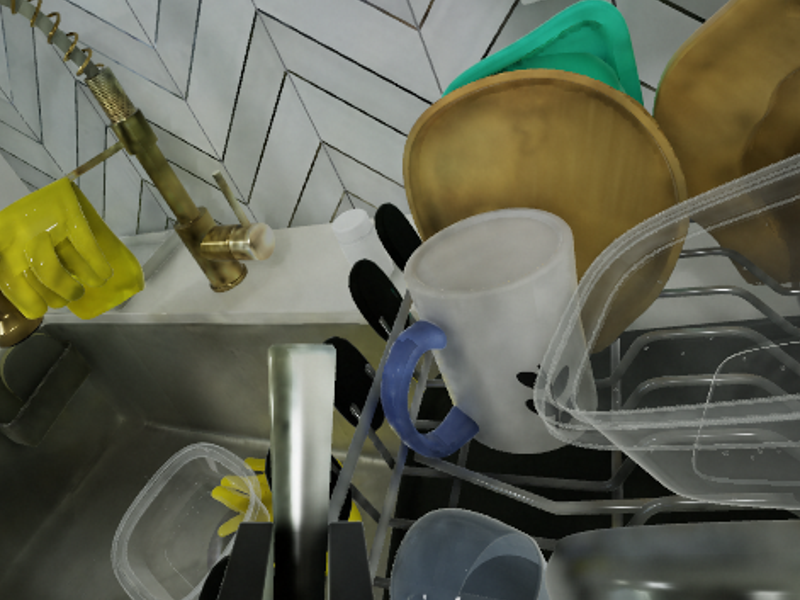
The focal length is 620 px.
Q: Which way is the white cup seen at (467, 284), left or right of the gripper jaws? Format: JSON
A: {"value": "right"}
Q: The gripper needs to line up with the dish rack seen at (377, 291); what side-to-side move does that take? I need it in centimeters. Format: JSON Count right as positive.
A: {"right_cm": 3.7}
Q: which way in the cam pic up or down so the jaws face the dish rack seen at (377, 291)
Format: JSON
A: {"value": "up"}
Q: would 30 cm of forward travel leave the gripper short of the white cup seen at (467, 284)
Format: JSON
A: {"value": false}
